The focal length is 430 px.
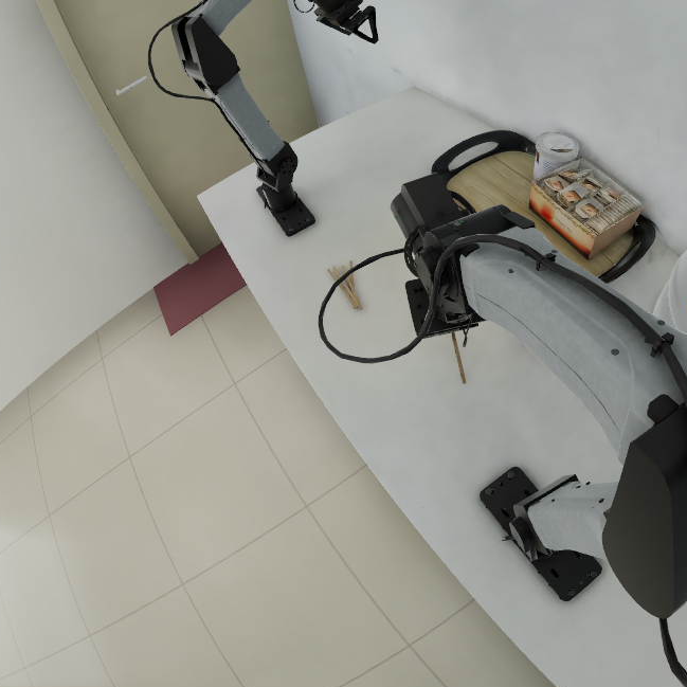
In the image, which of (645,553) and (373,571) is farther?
(373,571)

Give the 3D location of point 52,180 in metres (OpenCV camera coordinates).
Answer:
(-1.263, -0.644, 1.430)

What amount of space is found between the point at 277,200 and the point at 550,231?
55.5 centimetres

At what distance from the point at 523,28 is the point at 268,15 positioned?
1269 mm

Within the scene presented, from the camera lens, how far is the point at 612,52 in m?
0.49

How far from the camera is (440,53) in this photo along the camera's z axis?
88.6cm

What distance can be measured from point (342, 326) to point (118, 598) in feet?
5.18

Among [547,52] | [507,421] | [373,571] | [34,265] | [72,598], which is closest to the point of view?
[507,421]

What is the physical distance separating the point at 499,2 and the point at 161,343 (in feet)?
6.22

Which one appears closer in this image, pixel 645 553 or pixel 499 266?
pixel 645 553

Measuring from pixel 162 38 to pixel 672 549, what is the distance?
1.90 metres

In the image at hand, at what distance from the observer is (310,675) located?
1134 millimetres

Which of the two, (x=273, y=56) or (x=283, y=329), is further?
(x=273, y=56)

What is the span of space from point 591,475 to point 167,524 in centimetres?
153.7

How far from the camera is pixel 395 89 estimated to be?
3.859 ft

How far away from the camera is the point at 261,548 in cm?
138.9

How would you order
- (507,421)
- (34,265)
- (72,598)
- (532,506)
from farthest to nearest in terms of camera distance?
(34,265) → (72,598) → (507,421) → (532,506)

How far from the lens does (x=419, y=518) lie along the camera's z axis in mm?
541

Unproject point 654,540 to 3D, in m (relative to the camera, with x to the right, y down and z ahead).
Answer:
(0.126, 0.087, 0.131)

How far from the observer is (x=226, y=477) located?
60.95 inches

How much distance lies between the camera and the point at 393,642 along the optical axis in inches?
45.06

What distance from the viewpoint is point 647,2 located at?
0.37 m

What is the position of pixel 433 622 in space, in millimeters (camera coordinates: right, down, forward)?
(253, 906, 1149)
